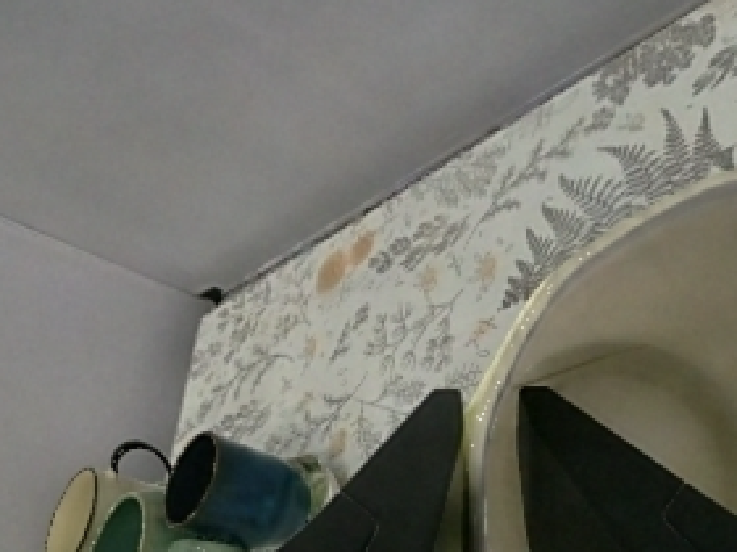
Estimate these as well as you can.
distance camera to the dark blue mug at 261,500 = 20 inches
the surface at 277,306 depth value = 28 inches
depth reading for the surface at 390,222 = 24 inches
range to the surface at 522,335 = 3 inches
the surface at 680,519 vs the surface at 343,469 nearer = The surface at 680,519
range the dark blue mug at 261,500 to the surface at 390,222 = 9 inches
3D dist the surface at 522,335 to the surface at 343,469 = 19 inches
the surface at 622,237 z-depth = 3 inches
